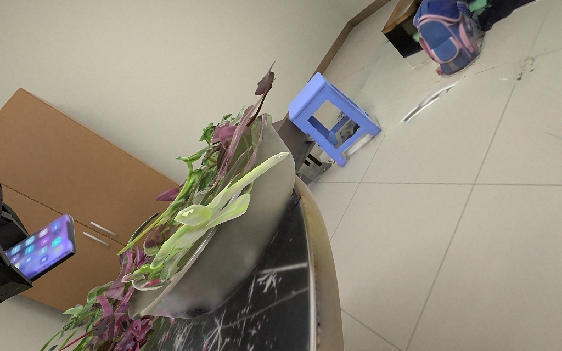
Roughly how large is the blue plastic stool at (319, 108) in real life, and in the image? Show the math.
Actual size ≈ 46.5 cm
Opposite edges: (300, 91), (355, 141)
Size in the image = √((355 − 300)² + (141 − 91)²) = 74 px
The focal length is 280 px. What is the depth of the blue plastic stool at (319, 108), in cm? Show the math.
Depth = focal length × actual size / size in the image = 280 × 46.5 / 74 = 175.9 cm
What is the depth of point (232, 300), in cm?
23.4
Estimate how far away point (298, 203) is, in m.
0.240
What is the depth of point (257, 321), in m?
0.188
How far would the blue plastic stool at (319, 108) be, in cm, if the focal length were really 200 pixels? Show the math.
Depth = focal length × actual size / size in the image = 200 × 46.5 / 74 = 125.7 cm
